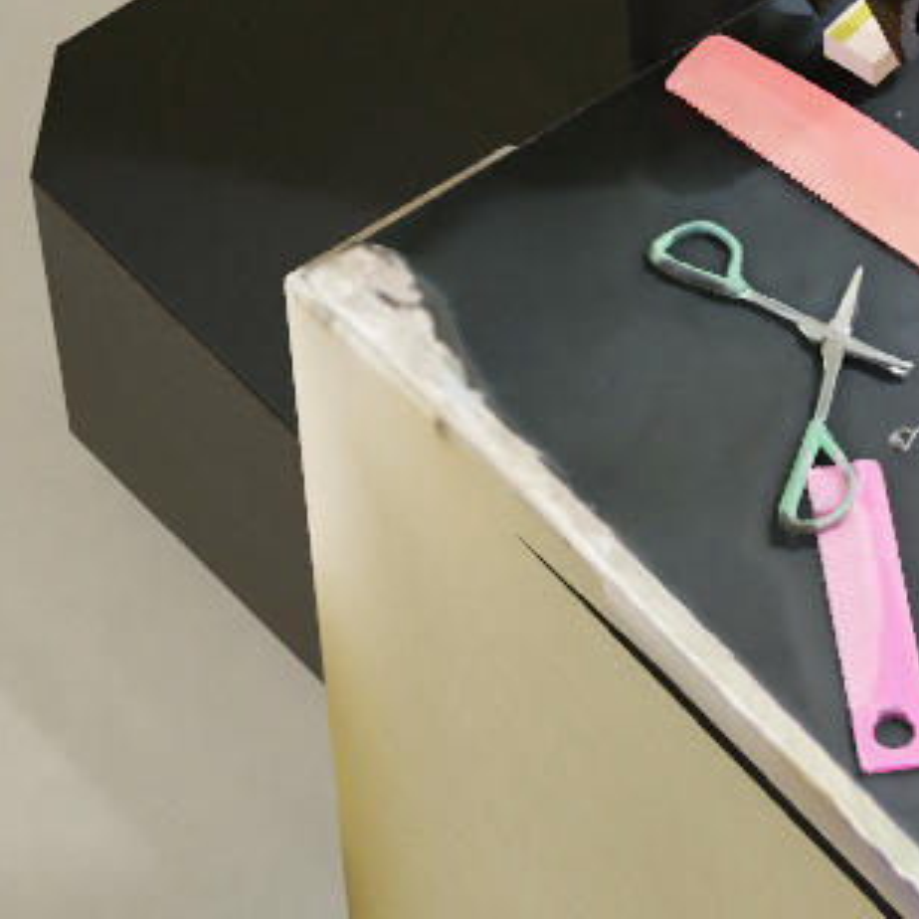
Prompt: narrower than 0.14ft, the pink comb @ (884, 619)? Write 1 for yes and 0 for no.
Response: 1

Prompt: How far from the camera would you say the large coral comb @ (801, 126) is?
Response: ~9.8ft.

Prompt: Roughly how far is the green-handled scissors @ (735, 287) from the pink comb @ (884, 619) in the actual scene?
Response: ~0.6ft.

